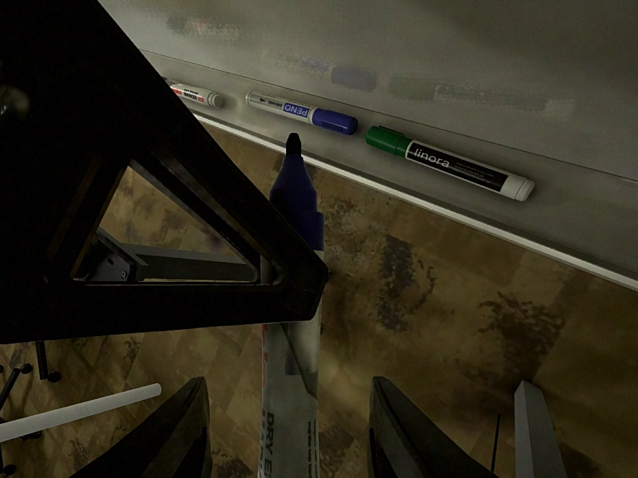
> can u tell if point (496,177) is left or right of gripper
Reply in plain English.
From the hand's current position, point (496,177) is to the right.
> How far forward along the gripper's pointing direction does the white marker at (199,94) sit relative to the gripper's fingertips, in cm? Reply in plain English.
The fingertips would draw level with the white marker at (199,94) after a forward move of 39.4 cm.
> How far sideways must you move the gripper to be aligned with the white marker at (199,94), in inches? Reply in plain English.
The horizontal offset in the image from the tool tip to the white marker at (199,94) is 4.2 in to the left.
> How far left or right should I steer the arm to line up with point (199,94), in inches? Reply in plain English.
Measured sideways from the fingers, the position of point (199,94) is 4.2 in to the left.
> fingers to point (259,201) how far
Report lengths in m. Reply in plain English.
Point (259,201) lies roughly 0.052 m from the fingertips.
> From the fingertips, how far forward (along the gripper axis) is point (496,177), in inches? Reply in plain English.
Along the tool axis, point (496,177) sits beyond the tool tip by 7.5 in.
